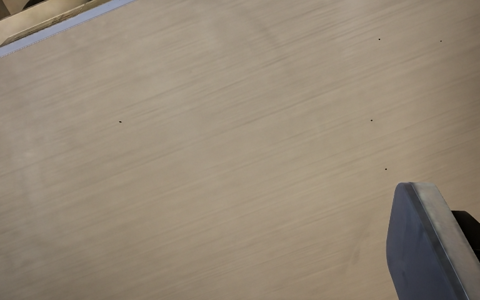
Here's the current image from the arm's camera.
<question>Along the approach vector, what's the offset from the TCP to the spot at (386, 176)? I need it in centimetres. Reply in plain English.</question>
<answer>The along-axis distance from the fingertips to the spot at (386, 176) works out to 26.8 cm.</answer>
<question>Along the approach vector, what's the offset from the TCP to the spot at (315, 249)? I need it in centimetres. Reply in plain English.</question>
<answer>The along-axis distance from the fingertips to the spot at (315, 249) works out to 25.8 cm.</answer>
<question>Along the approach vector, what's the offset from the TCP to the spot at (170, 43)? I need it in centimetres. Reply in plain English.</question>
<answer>The along-axis distance from the fingertips to the spot at (170, 43) works out to 25.7 cm.</answer>
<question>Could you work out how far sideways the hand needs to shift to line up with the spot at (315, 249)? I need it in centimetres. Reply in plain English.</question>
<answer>Centering the tool tip on the spot at (315, 249) calls for a sideways translation of 7.5 cm right.</answer>
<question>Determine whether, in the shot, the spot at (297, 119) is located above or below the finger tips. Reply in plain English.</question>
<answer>The spot at (297, 119) appears above the finger tips in the shot.</answer>
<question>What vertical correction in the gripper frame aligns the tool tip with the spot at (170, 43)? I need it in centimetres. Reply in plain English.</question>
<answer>The up/down offset of the spot at (170, 43) from the tool axis, in the tool frame, is 5.6 cm down.</answer>
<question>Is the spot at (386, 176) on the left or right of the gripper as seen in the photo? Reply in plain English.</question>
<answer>To reach the spot at (386, 176), the hand has to go right.</answer>
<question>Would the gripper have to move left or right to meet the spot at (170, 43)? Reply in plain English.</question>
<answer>To grasp the spot at (170, 43), the jaws have to slide left.</answer>
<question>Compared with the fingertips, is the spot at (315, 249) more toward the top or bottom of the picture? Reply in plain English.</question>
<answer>The spot at (315, 249) is closer to the bottom edge than the fingertips.</answer>
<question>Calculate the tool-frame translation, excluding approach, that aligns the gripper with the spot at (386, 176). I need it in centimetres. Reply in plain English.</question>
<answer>The alignment correction needed for the spot at (386, 176) in gripper coordinates is 12.9 cm right and 17.1 cm down.</answer>
